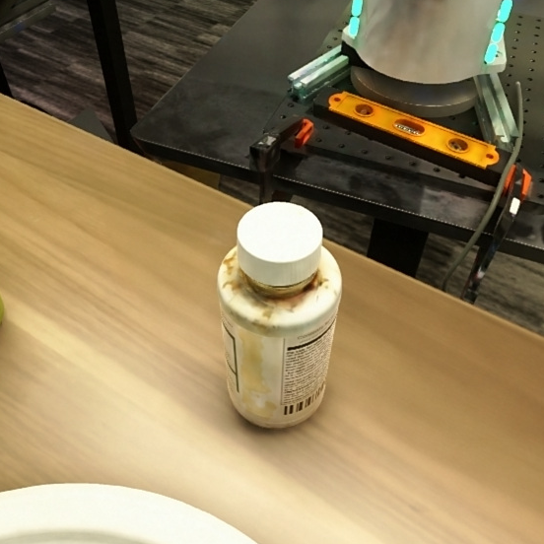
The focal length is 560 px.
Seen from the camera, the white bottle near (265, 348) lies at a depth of 0.18 meters.
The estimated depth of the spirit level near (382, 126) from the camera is 0.59 meters.
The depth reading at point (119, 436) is 0.23 meters.
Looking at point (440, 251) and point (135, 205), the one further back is point (440, 251).
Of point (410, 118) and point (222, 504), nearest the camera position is point (222, 504).
